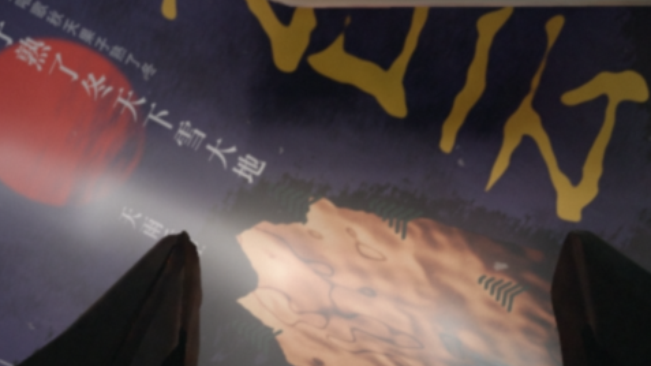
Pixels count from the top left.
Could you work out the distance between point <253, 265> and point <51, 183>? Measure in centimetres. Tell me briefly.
Estimated: 4.2 cm.
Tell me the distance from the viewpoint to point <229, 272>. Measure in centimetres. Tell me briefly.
Roughly 14.6 cm from the viewpoint.
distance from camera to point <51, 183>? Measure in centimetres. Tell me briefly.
That's 13.8 cm.
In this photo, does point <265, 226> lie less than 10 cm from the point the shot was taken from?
no
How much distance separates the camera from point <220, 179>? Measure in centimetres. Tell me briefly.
It's about 13.8 cm away.
